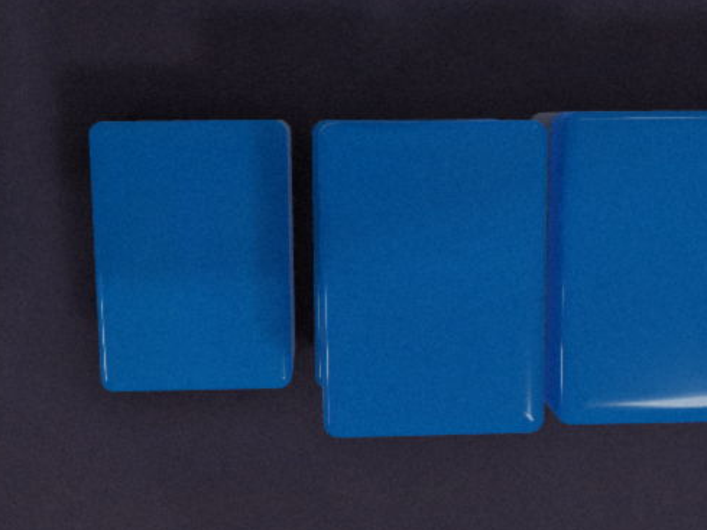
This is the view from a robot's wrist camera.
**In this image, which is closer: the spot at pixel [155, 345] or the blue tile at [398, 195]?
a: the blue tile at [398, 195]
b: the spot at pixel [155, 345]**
a

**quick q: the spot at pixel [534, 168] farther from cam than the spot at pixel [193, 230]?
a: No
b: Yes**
a

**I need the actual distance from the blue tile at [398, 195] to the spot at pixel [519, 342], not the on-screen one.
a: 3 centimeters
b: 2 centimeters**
a

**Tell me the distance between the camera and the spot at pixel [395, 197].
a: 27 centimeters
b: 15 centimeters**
b

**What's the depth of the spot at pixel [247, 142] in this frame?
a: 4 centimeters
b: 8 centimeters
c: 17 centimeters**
c

